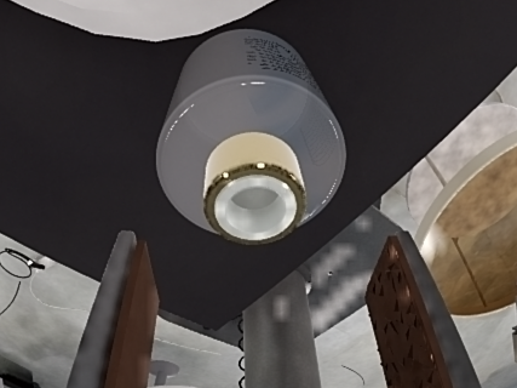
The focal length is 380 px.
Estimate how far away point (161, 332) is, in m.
1.747
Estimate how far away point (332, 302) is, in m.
0.992
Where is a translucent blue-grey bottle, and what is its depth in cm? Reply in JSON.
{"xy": [251, 93], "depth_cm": 10.9}
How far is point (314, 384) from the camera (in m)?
0.662
